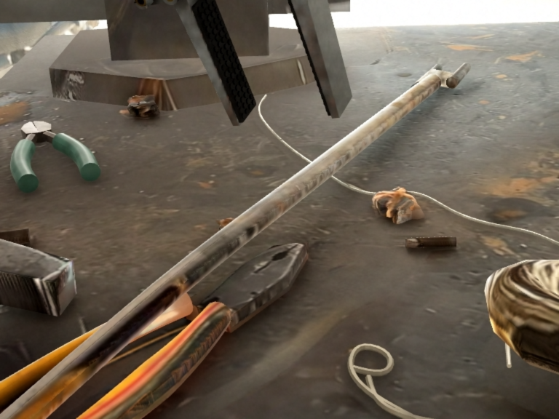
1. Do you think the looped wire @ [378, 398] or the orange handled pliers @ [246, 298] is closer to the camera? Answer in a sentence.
That's the looped wire.
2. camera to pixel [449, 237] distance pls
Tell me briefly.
Estimated at 46 centimeters.
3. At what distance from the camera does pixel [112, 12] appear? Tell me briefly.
Looks like 71 centimeters.
